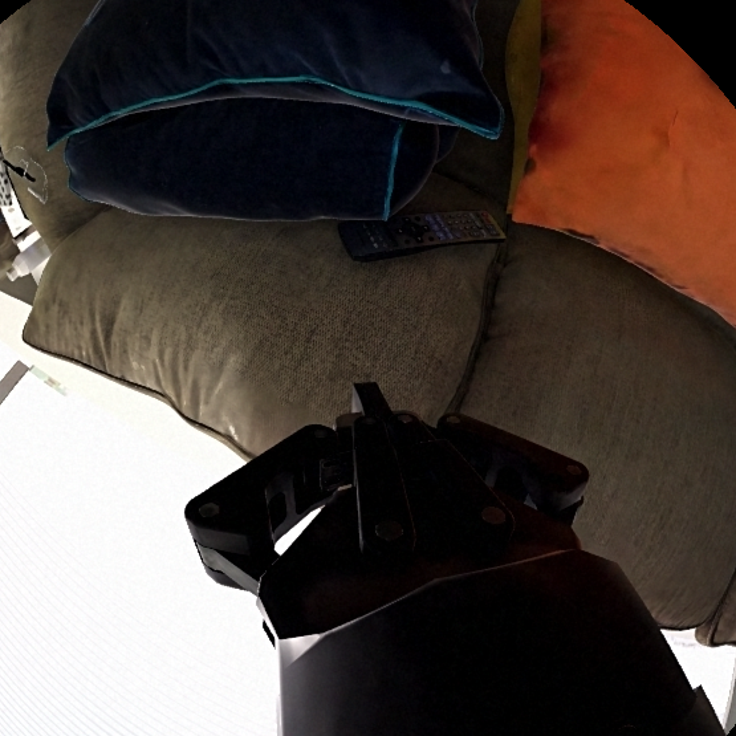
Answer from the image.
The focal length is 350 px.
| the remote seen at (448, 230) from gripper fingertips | 0.27 m |
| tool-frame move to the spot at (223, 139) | 0.09 m left; 0.17 m up; 0.16 m forward |
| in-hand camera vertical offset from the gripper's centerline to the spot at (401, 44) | 0.20 m up |
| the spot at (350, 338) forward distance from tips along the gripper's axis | 0.16 m |
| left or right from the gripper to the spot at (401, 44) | right |
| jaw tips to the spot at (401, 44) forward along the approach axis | 0.03 m |
